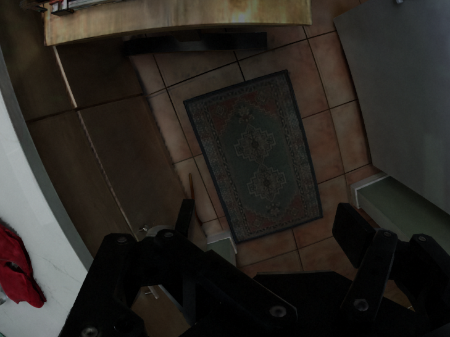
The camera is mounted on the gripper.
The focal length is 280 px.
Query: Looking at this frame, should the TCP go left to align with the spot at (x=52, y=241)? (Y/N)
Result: Y.
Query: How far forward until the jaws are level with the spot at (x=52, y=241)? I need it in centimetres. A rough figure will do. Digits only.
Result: 22
